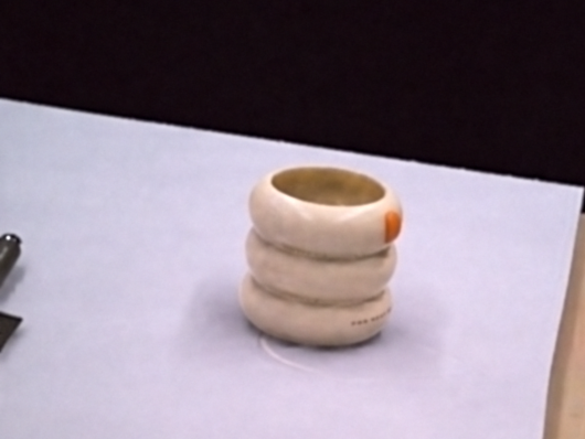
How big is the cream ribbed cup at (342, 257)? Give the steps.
Physical size ≈ 10.3 cm
Edges: (244, 247), (397, 263)
Size in the image = sqrt((397 - 244)^2 + (263 - 247)^2) = 154 px
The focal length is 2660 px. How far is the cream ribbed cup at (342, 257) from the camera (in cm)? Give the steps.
Depth = focal length * physical size / size in the image = 2660 * 10.3 / 154 = 177.9 cm
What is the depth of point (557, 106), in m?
2.90
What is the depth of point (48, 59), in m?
2.96
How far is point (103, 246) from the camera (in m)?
1.90
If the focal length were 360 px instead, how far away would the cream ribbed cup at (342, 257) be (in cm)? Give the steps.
Depth = focal length * physical size / size in the image = 360 * 10.3 / 154 = 24.1 cm
